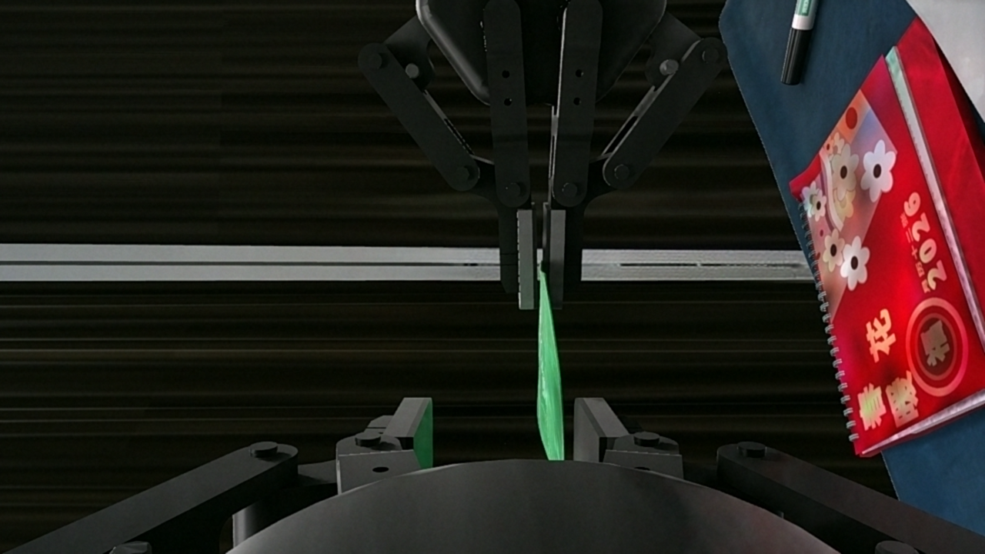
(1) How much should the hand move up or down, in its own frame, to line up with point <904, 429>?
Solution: Down: 6.0 centimetres.
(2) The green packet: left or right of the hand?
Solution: Right.
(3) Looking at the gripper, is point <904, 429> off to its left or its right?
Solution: Right.
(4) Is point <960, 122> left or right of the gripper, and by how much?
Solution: Right: 23.4 centimetres.
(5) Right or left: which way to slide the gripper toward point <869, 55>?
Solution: Right.
